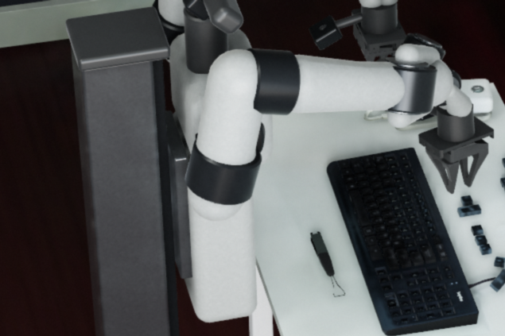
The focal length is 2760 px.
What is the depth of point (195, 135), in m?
3.838
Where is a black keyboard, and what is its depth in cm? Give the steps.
Location: (429, 288)
Opposite edges: (357, 259), (446, 228)
Size in the image = √((446 − 357)² + (259 − 228)²) = 94 px
Real size ≈ 14.9 cm
Depth = focal length × real size ÷ size in the image = 2760 × 14.9 ÷ 94 = 437.5 cm
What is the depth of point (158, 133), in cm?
387.3
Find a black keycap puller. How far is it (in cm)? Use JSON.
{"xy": [322, 254], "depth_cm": 421.1}
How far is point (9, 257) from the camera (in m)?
5.393
